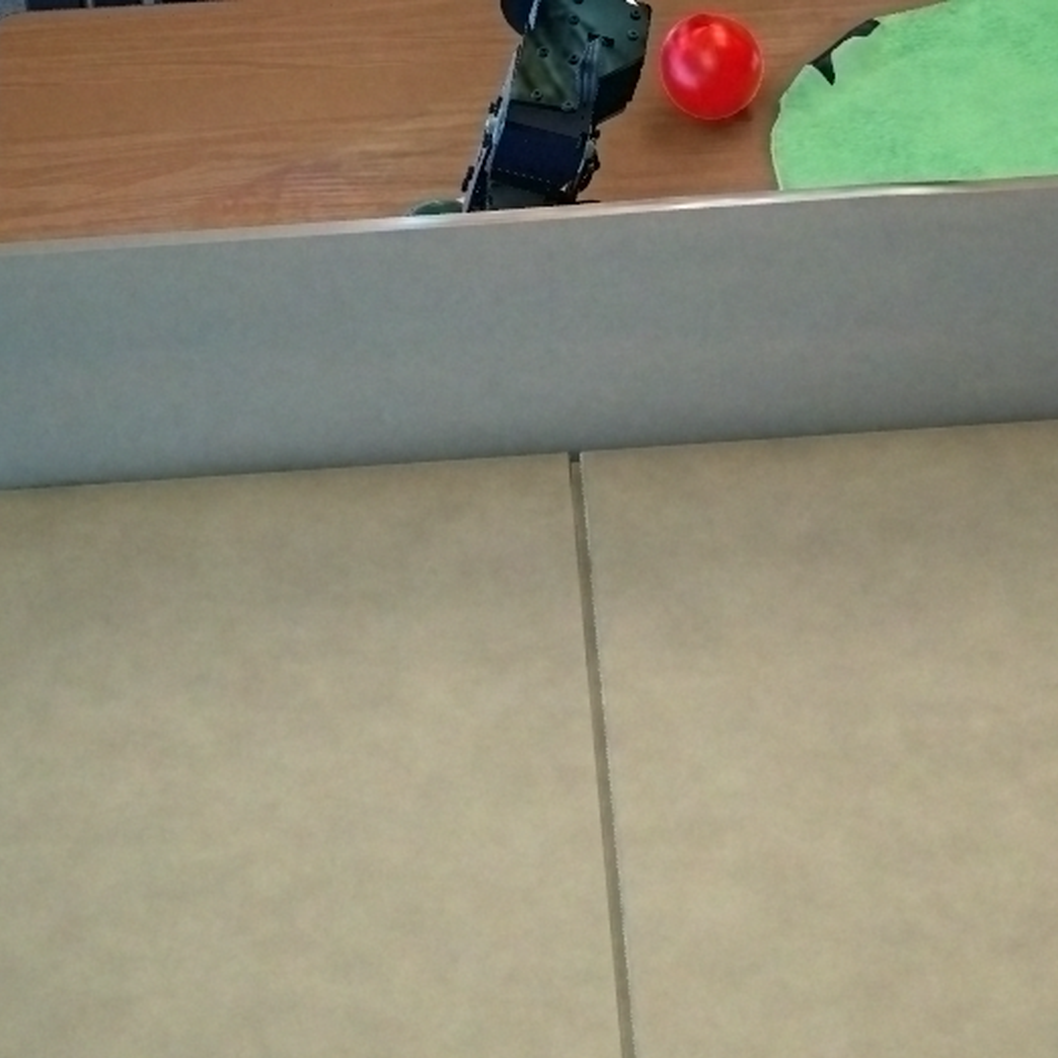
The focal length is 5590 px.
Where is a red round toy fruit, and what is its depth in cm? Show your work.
Location: (720, 69)
Edges: (712, 14), (712, 119)
Apparent span = 119 − 14 = 105 px
Actual span ≈ 4.6 cm
Distance from the camera = focal length × actual span ÷ apparent span = 5590 × 4.6 ÷ 105 = 244.9 cm
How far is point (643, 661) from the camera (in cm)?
218.3
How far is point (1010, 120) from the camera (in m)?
2.469
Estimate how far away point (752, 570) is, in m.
2.221
